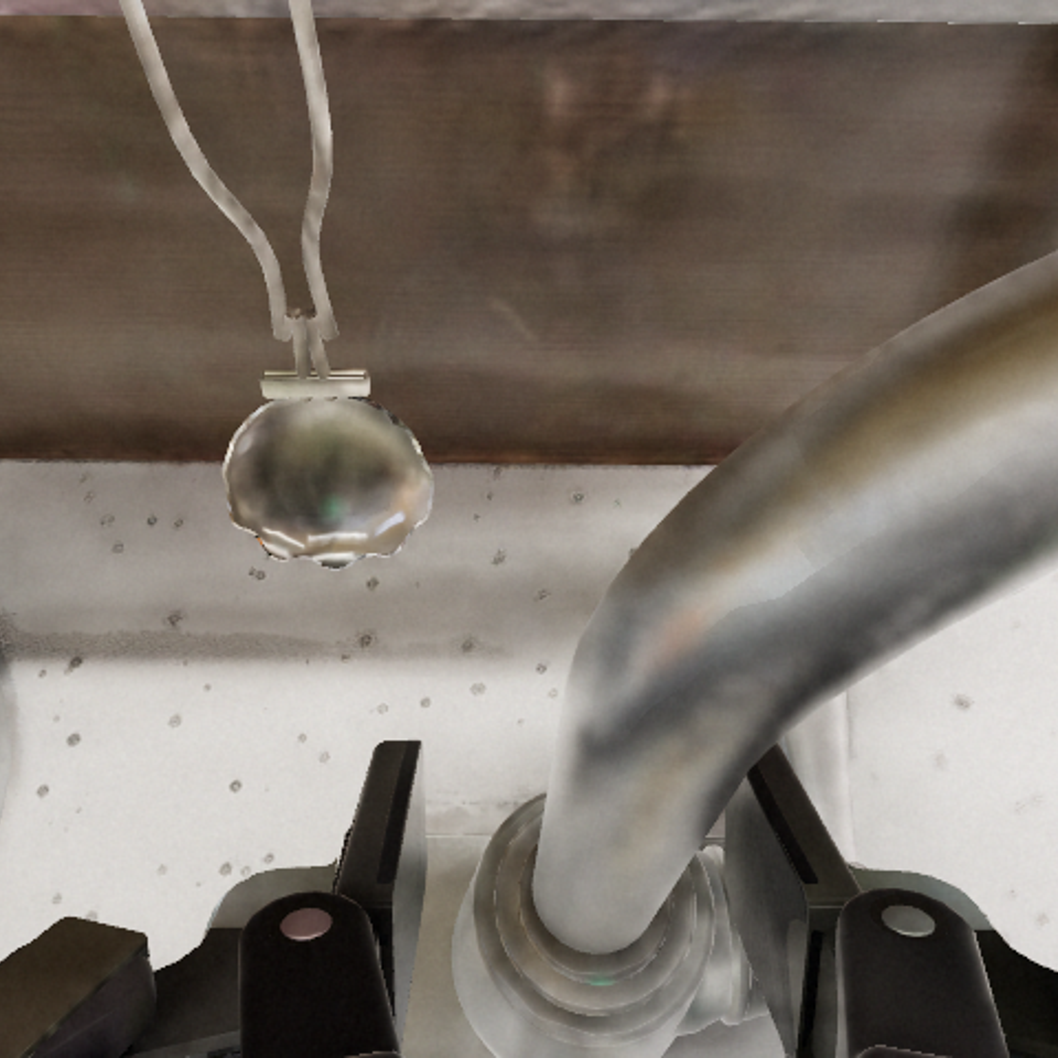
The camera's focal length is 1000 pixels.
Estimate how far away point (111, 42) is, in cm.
18.6
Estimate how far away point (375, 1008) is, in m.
0.080
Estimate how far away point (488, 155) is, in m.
0.206
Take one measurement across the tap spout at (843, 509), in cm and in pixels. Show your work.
Actual size ≈ 1.8 cm
Edges: (773, 416), (936, 632)
Apparent size = √((936 − 773)² + (632 − 416)²) = 271 px
